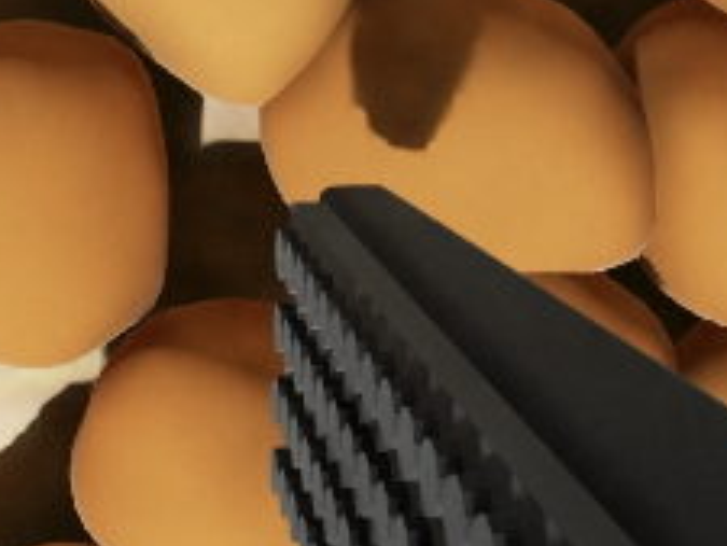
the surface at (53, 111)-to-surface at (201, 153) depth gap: 29 mm.
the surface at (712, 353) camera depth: 157 mm.
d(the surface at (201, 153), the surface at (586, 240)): 38 mm.
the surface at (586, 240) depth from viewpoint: 146 mm.
